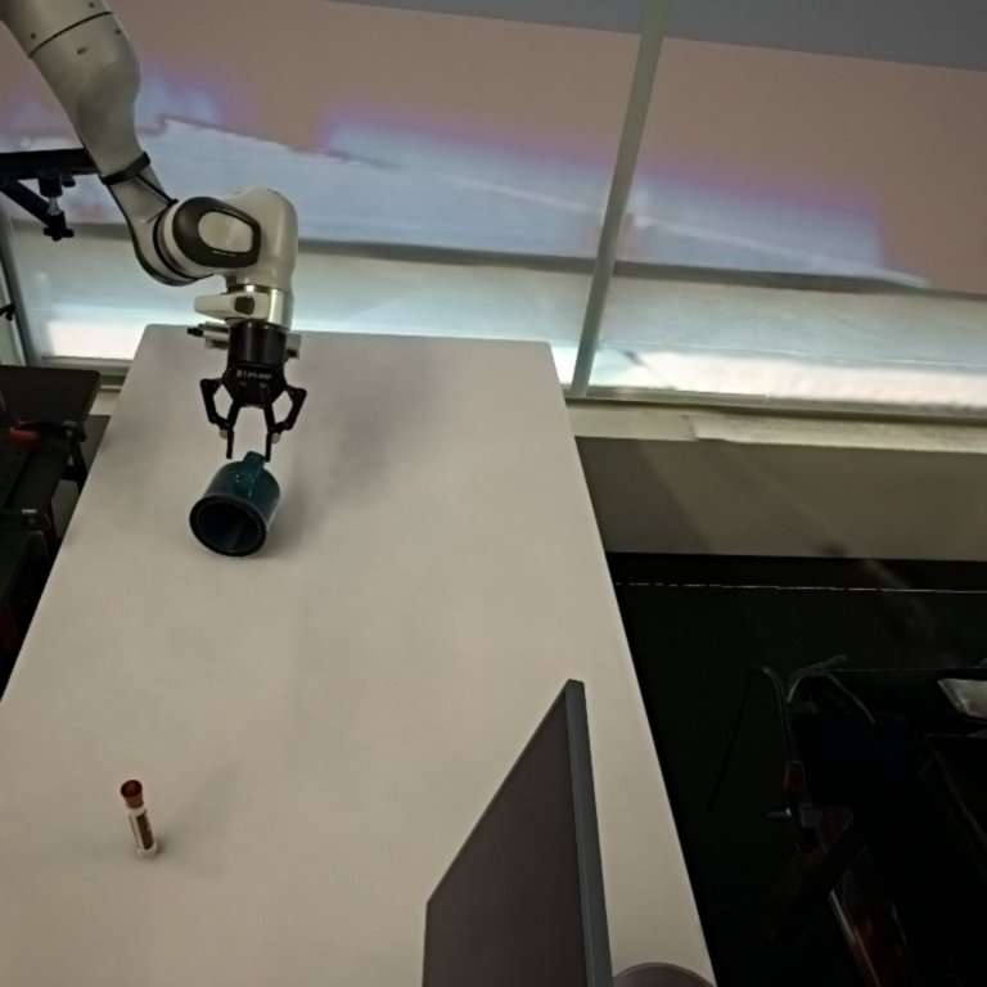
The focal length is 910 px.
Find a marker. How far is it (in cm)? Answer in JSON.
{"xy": [138, 821], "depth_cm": 87.1}
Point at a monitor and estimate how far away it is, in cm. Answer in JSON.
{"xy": [553, 933], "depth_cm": 46.7}
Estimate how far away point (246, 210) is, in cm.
117.0
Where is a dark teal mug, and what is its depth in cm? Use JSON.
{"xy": [233, 491], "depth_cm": 119.1}
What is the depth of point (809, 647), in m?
2.393
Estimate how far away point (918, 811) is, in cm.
114.6
